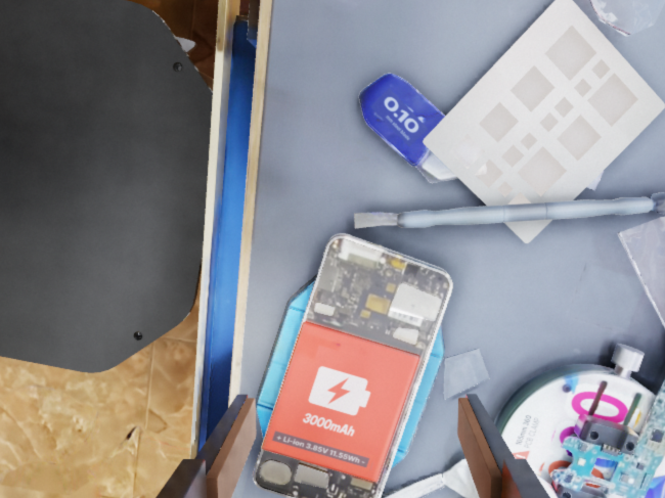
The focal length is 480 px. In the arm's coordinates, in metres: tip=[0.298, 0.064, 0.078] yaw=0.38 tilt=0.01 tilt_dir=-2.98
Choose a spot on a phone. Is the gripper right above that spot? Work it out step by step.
Phone: at (359, 322)
Where the gripper would land: (360, 336)
Gap right in the picture ≈ 0.000 m
Gap up in the picture ≈ 0.008 m
Picture right, in the arm's axes = (cos(yaw), sin(yaw)) = (cos(0.38), sin(0.38)) = (0.929, 0.371)
Picture up, in the arm's axes = (-sin(yaw), cos(yaw)) = (-0.371, 0.929)
Move = gap right × picture right + gap up × picture up = 0.000 × (0.929, 0.371) + 0.008 × (-0.371, 0.929) = (-0.003, 0.007) m
Target = tip + move = (0.298, 0.064) + (-0.003, 0.007) = (0.295, 0.071) m
Distance to move = √((-0.003)² + 0.007²) = 0.008 m
Lined up (within 0.02 m)? 0.008 < 0.02, so yes
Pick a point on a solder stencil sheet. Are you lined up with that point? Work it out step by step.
Solder stencil sheet: at (504, 148)
Where the gripper would land: (360, 336)
Gap right in the picture ≈ 0.077 m
Gap up in the picture ≈ 0.101 m
Picture right, in the arm's axes = (cos(yaw), sin(yaw)) = (cos(0.38), sin(0.38)) = (0.929, 0.371)
Picture up, in the arm's axes = (-sin(yaw), cos(yaw)) = (-0.371, 0.929)
Move = gap right × picture right + gap up × picture up = 0.077 × (0.929, 0.371) + 0.101 × (-0.371, 0.929) = (0.034, 0.122) m
Target = tip + move = (0.298, 0.064) + (0.034, 0.122) = (0.332, 0.186) m
Distance to move = √(0.034² + 0.122²) = 0.127 m
Lined up (within 0.02 m)? 0.127 ≥ 0.02, so no
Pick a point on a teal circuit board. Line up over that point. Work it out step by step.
Teal circuit board: at (644, 465)
Where the gripper would land: (360, 336)
Gap right in the picture ≈ 0.153 m
Gap up in the picture ≈ -0.069 m
Picture right, in the arm's axes = (cos(yaw), sin(yaw)) = (cos(0.38), sin(0.38)) = (0.929, 0.371)
Picture up, in the arm's axes = (-sin(yaw), cos(yaw)) = (-0.371, 0.929)
Move = gap right × picture right + gap up × picture up = 0.153 × (0.929, 0.371) + (-0.069) × (-0.371, 0.929) = (0.168, -0.007) m
Target = tip + move = (0.298, 0.064) + (0.168, -0.007) = (0.466, 0.057) m
Distance to move = √(0.168² + (-0.007)²) = 0.168 m
Already lined up (within 0.02 m)? 0.168 ≥ 0.02, so no
